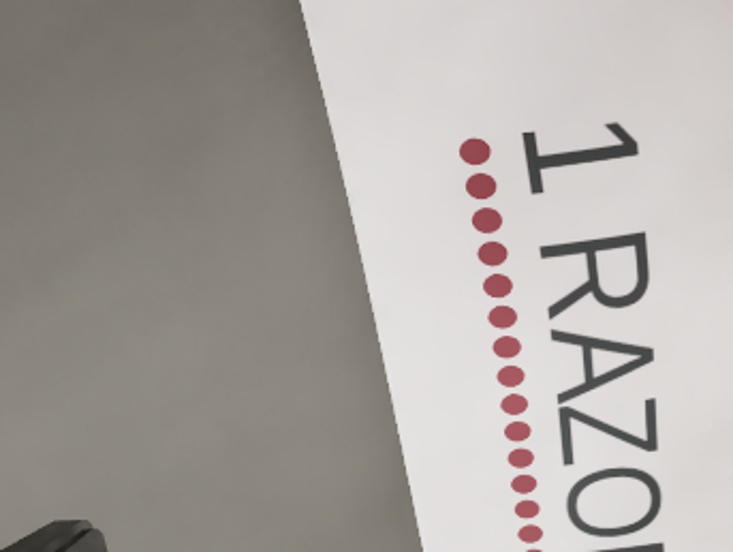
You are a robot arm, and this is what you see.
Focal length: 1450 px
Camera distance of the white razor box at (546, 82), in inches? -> 7.5
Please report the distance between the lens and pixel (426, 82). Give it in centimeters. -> 19.0
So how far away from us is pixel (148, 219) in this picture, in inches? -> 9.6
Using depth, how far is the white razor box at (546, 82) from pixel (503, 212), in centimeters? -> 2.1
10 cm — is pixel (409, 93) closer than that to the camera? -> No.
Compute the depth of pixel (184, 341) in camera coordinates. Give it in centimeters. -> 25.9
